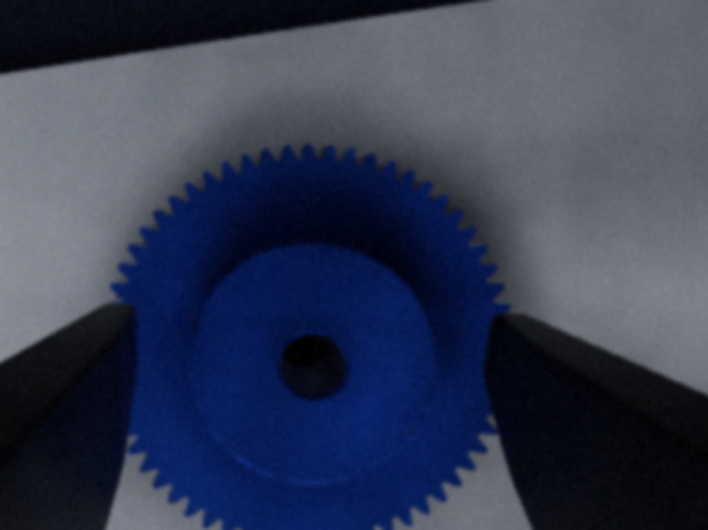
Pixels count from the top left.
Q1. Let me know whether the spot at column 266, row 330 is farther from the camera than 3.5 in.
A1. Yes

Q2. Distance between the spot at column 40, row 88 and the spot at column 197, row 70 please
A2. The distance is about 1.0 in.

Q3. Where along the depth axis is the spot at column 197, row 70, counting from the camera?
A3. Maybe 5.1 in.

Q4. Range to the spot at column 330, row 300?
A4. Roughly 4.5 in from the viewpoint.

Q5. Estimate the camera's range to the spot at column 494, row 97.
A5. It's roughly 5.3 in from the lens.

